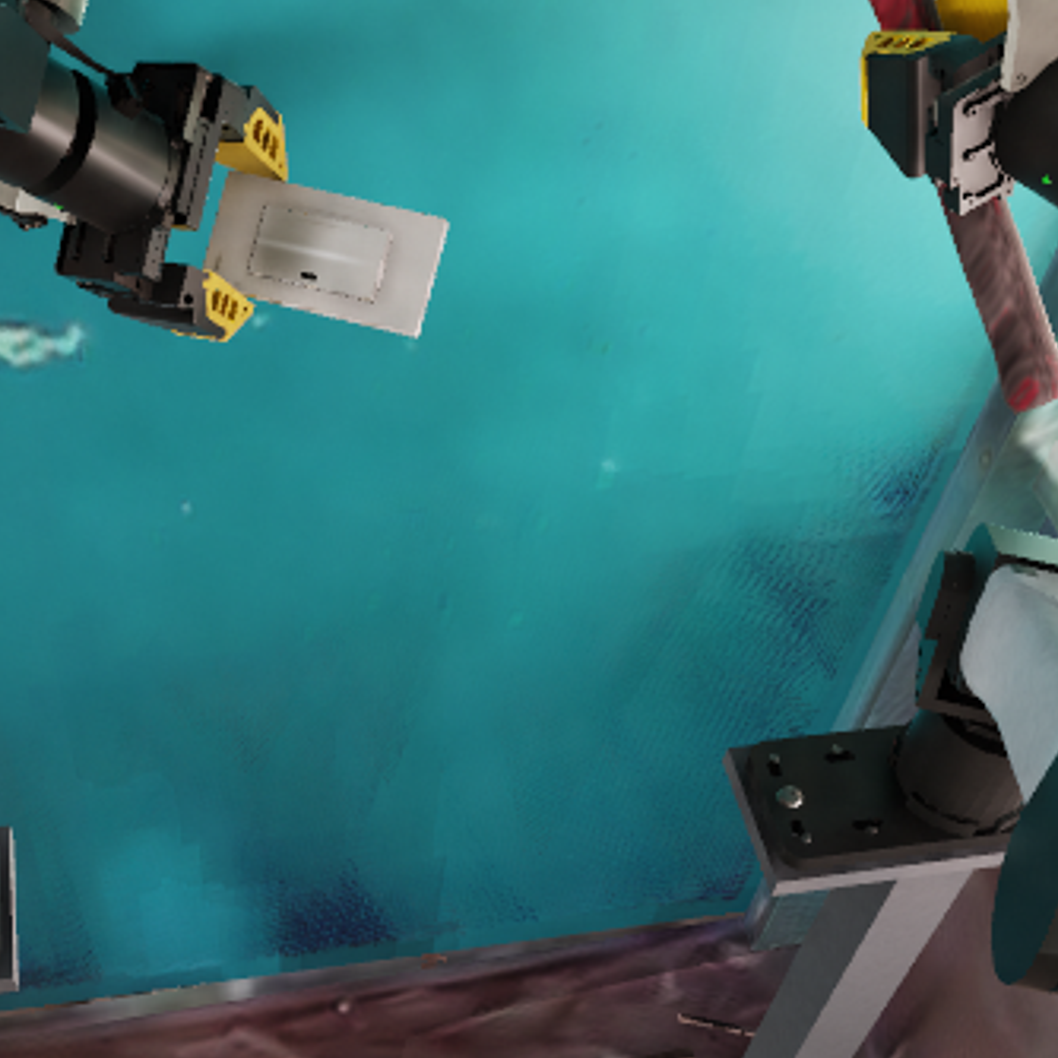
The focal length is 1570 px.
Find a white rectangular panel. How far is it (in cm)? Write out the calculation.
Location: (331, 264)
Edges: (212, 226), (433, 279)
Size in pixels = sqrt((433 - 212)^2 + (279 - 226)^2) = 227 px
True size: about 11.7 cm
Distance = focal length * true size / size in pixels = 1570 * 11.7 / 227 = 80.9 cm
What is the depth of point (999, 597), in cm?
64.4
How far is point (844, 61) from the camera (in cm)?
93.4
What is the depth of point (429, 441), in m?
1.11
